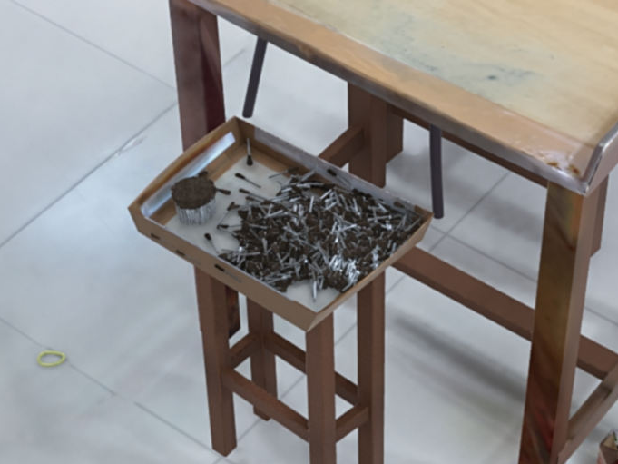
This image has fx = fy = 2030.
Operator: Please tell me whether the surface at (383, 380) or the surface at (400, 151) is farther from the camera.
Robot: surface at (400, 151)
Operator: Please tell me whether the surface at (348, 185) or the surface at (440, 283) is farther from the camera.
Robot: surface at (440, 283)
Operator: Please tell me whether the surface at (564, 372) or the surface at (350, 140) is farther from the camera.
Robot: surface at (350, 140)
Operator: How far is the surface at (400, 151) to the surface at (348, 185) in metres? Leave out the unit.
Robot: 0.92
